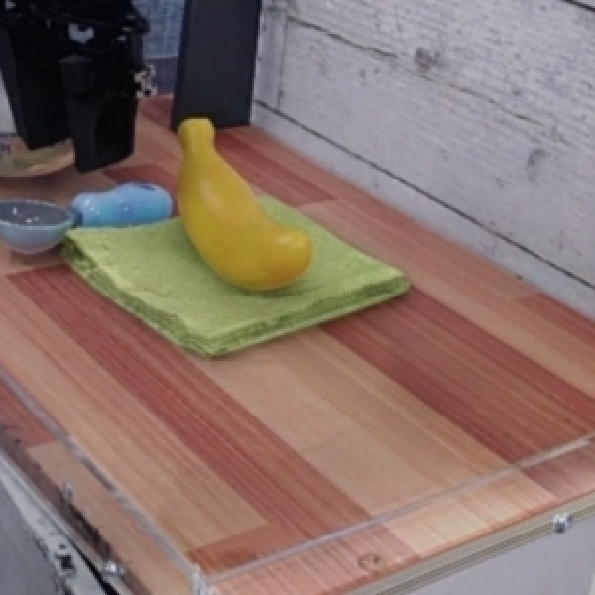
For the log: distance between the scoop at [32, 219] and the yellow banana at [252, 242]? Answer in inches. Use a full sentence.
The real-world distance between the scoop at [32, 219] and the yellow banana at [252, 242] is approximately 4.3 in.
What's the z-distance of the scoop at [32, 219] from the camera? Answer in inches. Use a full sentence.
From where the picture was taken, the scoop at [32, 219] is about 21.5 in away.
Compute the depth of the yellow banana at [252, 242] in camera coordinates. Answer in inches. Use a full sentence.
Seen from the camera, the yellow banana at [252, 242] lies at a depth of 19.4 in.
Who's closer to the camera, the spot at pixel [572, 552] or the spot at pixel [62, 199]? Use a full sentence.
Checking the spot at pixel [572, 552] against the spot at pixel [62, 199], the one with less depth is the spot at pixel [572, 552].
Quick one: the spot at pixel [417, 258] or the spot at pixel [153, 12], which is farther out from the camera? Use a full sentence.
Out of the spot at pixel [153, 12] and the spot at pixel [417, 258], the one further from the camera is the spot at pixel [153, 12].
